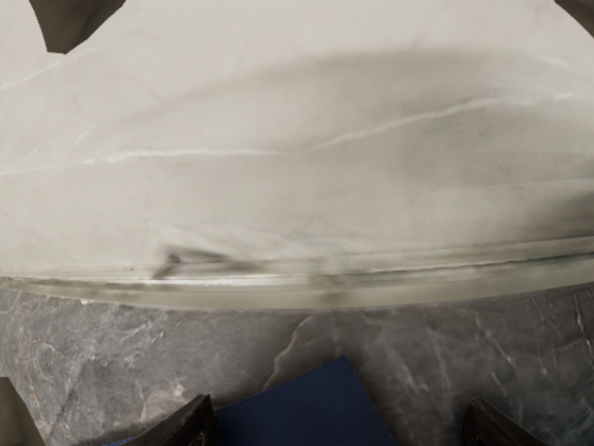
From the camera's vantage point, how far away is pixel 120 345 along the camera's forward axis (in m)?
0.14

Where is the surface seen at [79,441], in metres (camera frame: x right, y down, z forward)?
(-0.135, 0.123, 0.106)

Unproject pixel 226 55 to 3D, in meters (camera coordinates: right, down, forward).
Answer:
(-0.022, -0.050, 0.077)

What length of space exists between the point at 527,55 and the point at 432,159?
0.170 ft

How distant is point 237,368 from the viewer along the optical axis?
116 mm

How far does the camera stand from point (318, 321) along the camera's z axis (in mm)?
120

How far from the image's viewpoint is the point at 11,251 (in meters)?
0.22

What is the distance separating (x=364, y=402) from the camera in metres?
0.09

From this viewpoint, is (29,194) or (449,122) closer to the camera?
(449,122)

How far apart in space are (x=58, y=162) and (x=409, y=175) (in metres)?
0.17

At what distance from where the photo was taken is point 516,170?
0.09m

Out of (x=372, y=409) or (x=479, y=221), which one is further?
(x=479, y=221)

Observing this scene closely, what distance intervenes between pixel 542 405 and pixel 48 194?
272 millimetres

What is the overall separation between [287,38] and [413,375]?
0.12 meters

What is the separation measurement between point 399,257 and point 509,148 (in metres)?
0.08

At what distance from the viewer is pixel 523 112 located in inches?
2.92

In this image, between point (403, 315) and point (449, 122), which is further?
point (403, 315)

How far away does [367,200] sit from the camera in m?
0.12

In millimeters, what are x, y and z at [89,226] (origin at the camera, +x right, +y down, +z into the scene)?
(-134, 0, 157)

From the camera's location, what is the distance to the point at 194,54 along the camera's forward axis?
7.6 centimetres

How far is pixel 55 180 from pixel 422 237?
0.656 feet
